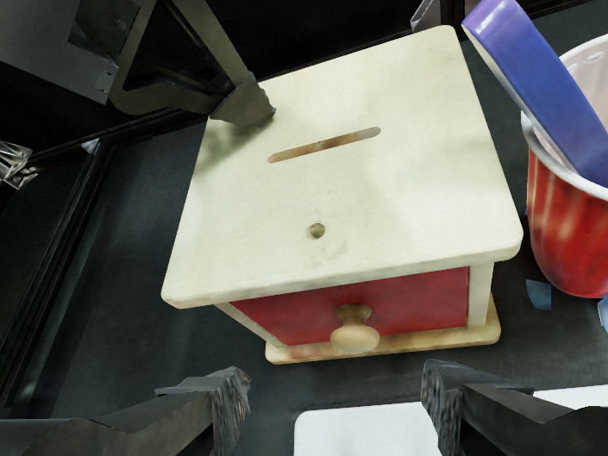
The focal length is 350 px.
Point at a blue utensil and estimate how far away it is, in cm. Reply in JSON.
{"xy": [527, 75], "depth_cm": 10.4}
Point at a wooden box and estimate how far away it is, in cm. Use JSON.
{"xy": [332, 183], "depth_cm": 15.8}
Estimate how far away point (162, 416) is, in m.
0.07
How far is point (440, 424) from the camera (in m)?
0.09
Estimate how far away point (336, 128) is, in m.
0.18
